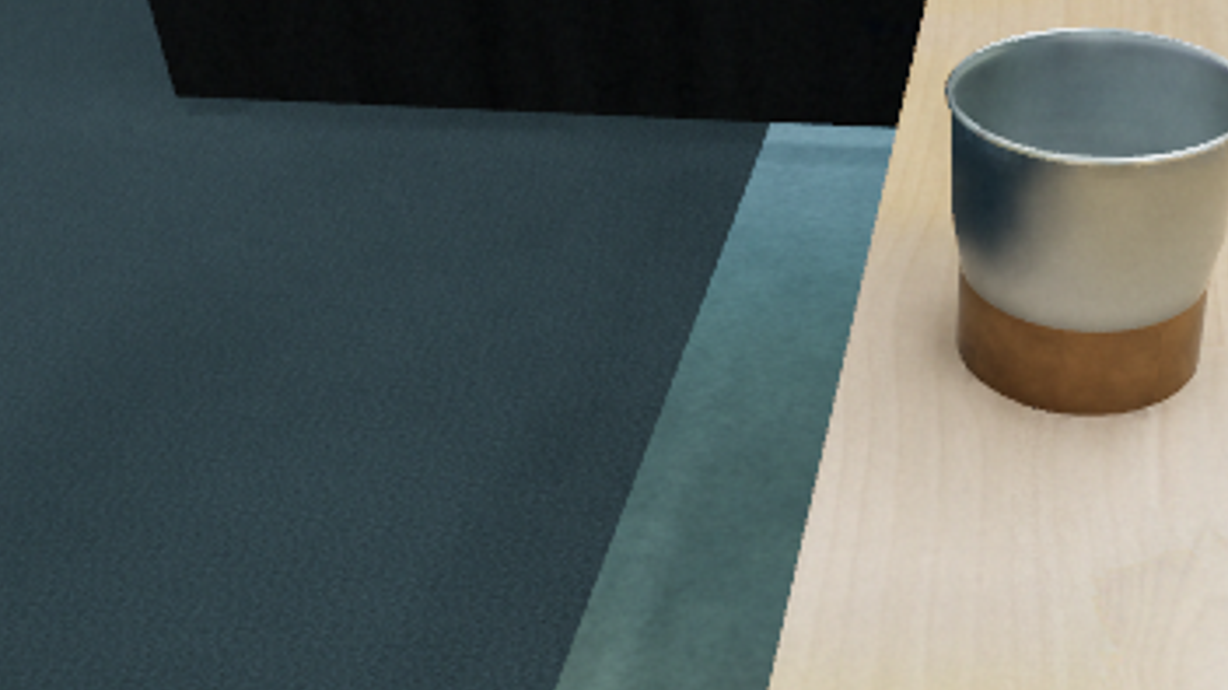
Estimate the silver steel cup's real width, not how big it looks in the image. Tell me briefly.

The span of the silver steel cup from edge to edge is 0.070 m.

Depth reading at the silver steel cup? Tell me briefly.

The silver steel cup sits 0.366 m from the camera.

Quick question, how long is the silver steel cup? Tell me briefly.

End to end, the silver steel cup spans about 0.109 m.

